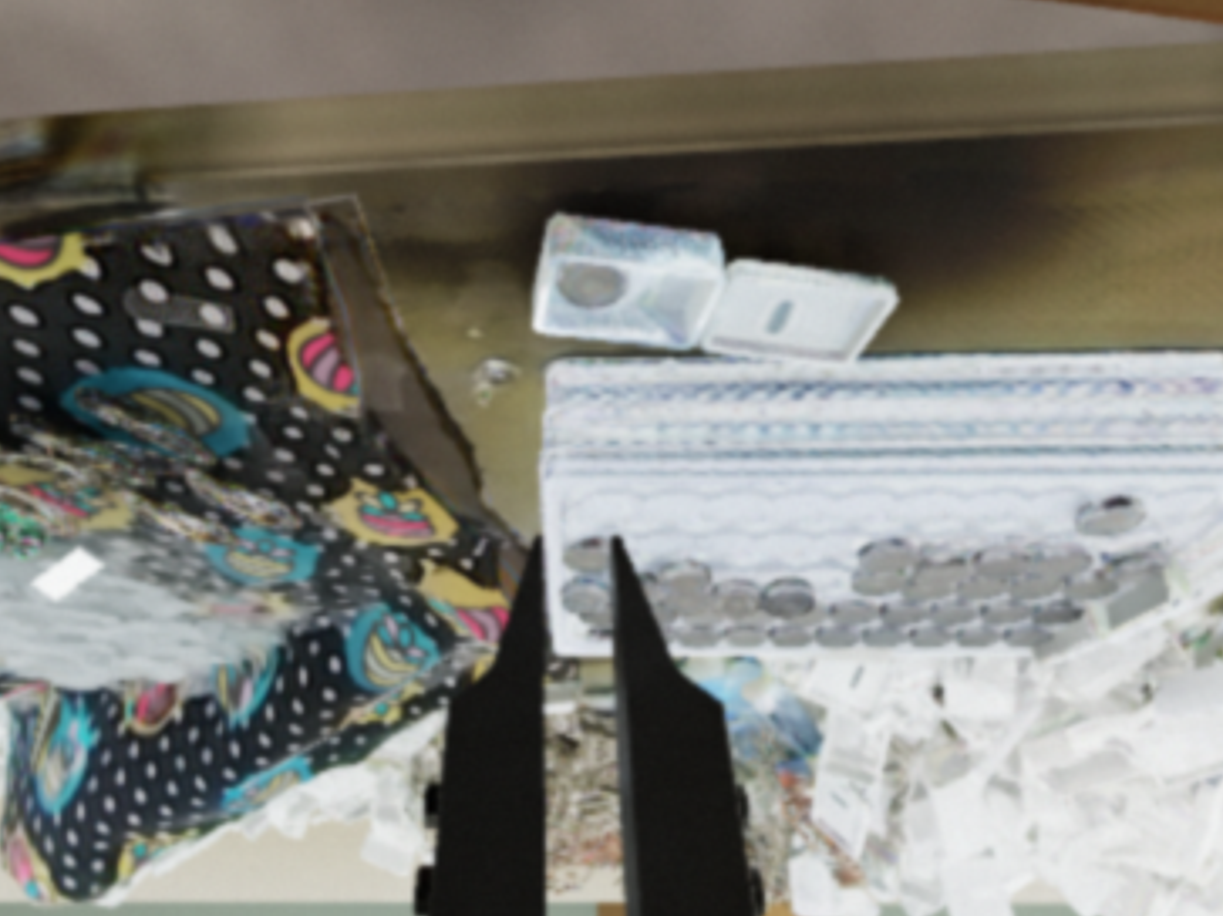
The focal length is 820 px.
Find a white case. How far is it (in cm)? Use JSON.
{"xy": [843, 304], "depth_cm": 13.1}
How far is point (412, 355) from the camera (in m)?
0.153
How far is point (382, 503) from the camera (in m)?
0.192
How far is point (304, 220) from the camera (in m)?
0.124
